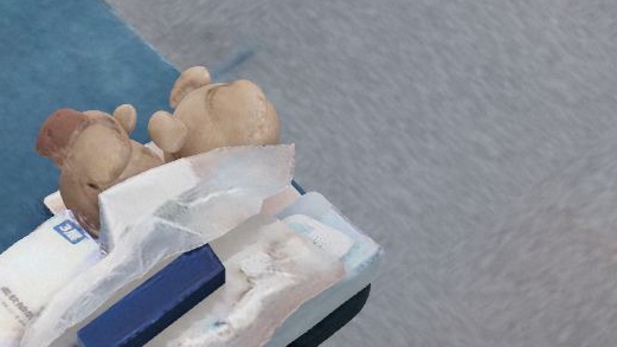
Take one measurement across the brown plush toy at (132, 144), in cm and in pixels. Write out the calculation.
Actual span ~ 22.2 cm
Endpoints: (59, 180), (255, 84)
Span in the image = sqrt((255 - 59)**2 + (180 - 84)**2) = 218 px
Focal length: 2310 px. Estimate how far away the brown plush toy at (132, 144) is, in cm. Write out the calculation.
Distance from the camera = focal length * actual span / span in the image = 2310 * 22.2 / 218 = 235.2 cm
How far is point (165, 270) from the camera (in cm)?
222.2
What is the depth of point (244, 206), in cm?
227.2
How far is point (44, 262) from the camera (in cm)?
225.9
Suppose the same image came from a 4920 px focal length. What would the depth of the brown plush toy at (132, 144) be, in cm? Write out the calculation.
Distance from the camera = focal length * actual span / span in the image = 4920 * 22.2 / 218 = 501.0 cm
